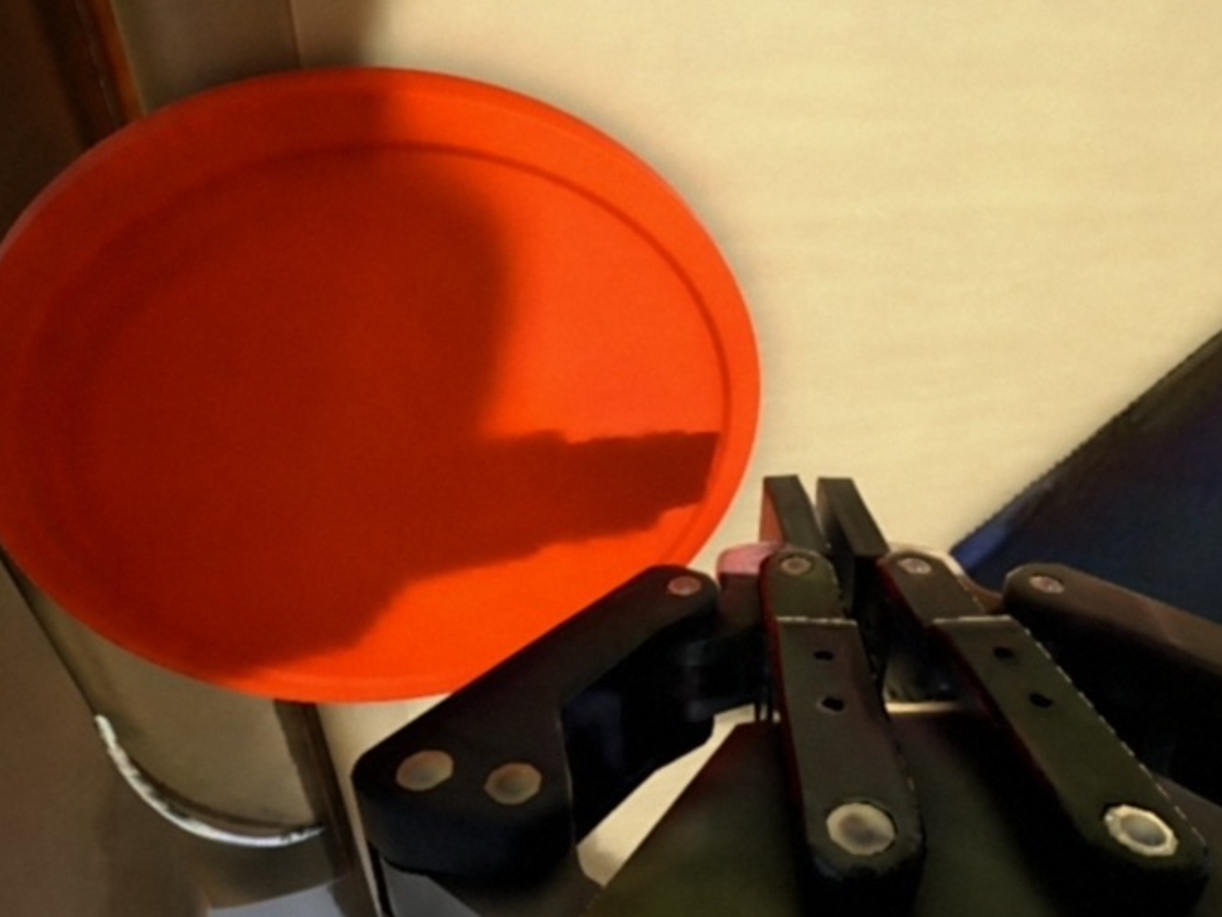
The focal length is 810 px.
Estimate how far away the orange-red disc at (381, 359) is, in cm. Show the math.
Physical size: about 14.6 cm
Edges: (11, 558), (682, 198)
Size in the image = sqrt((682 - 11)^2 + (558 - 198)^2) = 761 px
Distance = focal length * physical size / size in the image = 810 * 14.6 / 761 = 15.5 cm
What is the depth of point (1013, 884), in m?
0.076
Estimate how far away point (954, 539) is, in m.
0.279
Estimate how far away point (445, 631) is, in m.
0.213
